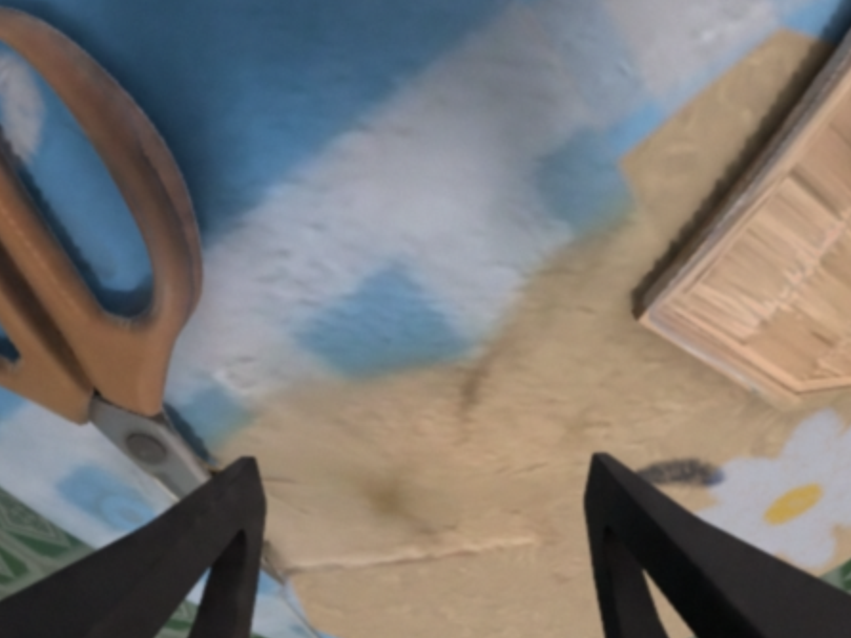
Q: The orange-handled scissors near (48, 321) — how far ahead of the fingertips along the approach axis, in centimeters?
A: 4.4 centimeters.
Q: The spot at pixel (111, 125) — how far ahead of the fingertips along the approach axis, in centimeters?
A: 3.2 centimeters.
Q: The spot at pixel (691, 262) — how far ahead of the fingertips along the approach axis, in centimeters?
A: 4.2 centimeters.
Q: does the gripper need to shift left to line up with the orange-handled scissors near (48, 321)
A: Yes.
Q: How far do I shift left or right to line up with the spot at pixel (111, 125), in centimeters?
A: 6.7 centimeters to the left.
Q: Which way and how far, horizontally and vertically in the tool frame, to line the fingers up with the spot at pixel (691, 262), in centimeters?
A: 6.7 centimeters to the right and 2.9 centimeters up.
